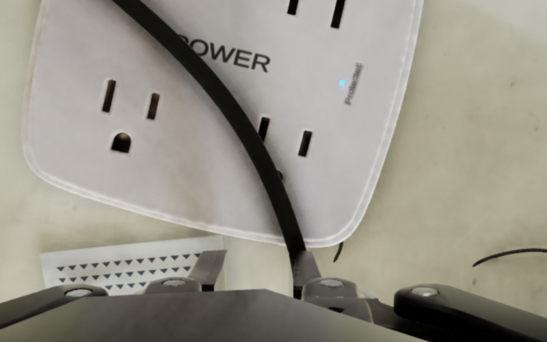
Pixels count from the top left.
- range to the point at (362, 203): 0.180m
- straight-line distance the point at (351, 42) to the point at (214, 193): 0.057m
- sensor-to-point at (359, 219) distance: 0.181m
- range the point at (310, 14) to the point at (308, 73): 0.016m
